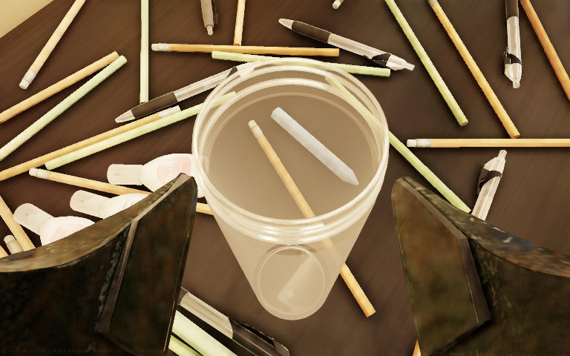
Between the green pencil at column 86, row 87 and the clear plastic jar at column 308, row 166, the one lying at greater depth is the green pencil.
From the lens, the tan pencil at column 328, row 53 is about 37.3 cm away.
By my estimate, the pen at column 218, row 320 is 26.0 cm from the camera.
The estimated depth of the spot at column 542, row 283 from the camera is 6.6 cm.
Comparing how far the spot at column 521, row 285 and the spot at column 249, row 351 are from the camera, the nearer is the spot at column 521, row 285.
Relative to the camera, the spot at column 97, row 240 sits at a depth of 9.0 cm.
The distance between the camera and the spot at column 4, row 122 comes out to 35.0 cm.
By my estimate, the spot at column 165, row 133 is 34.1 cm from the camera.
